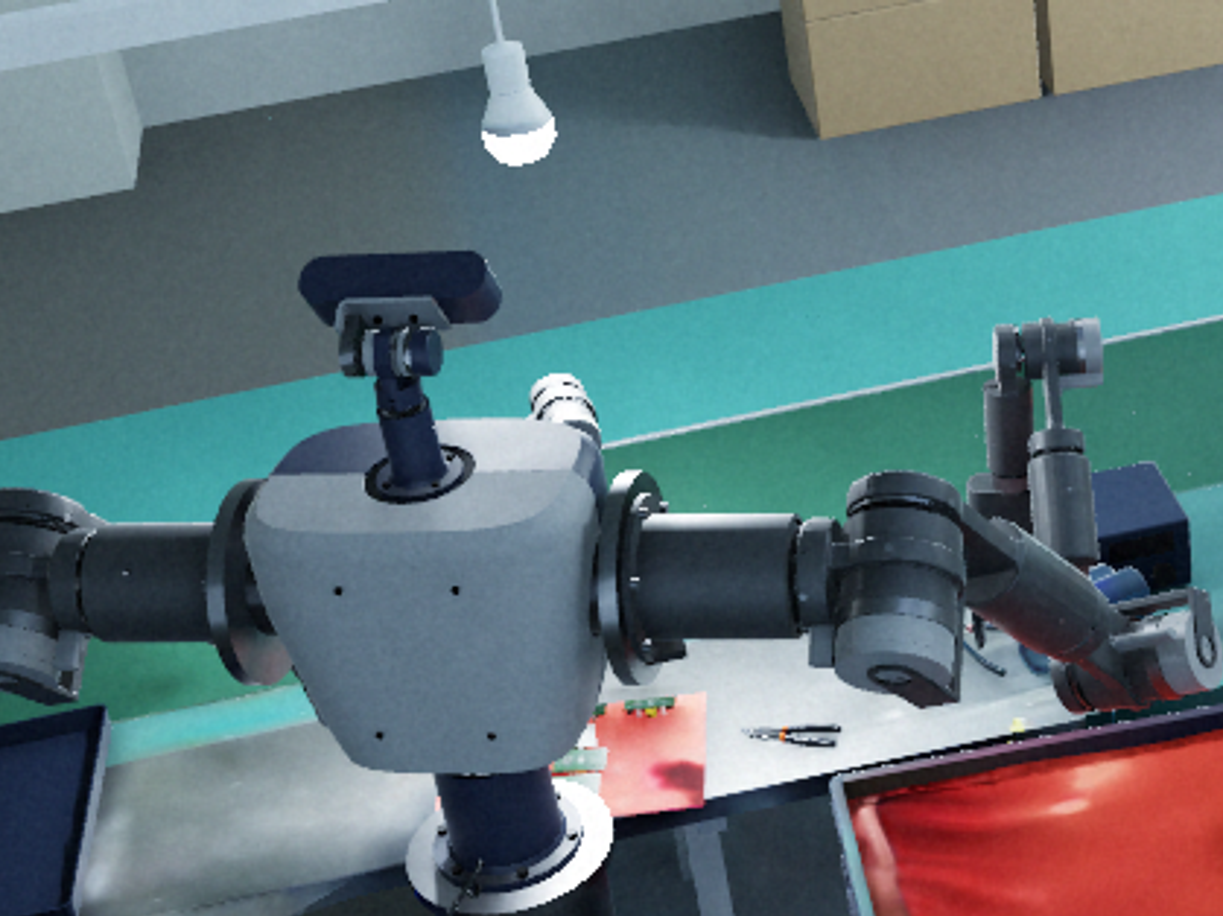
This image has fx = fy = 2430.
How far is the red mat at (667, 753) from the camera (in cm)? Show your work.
Physical span ≈ 10.5 cm
Edge pixels: (607, 760), (705, 749)
Apparent span = sqrt((705 - 607)^2 + (760 - 749)^2) = 99 px
Depth = focal length * physical span / apparent span = 2430 * 10.5 / 99 = 257.7 cm
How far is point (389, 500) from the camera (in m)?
1.944
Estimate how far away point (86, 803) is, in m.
2.611
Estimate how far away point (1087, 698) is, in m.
2.224
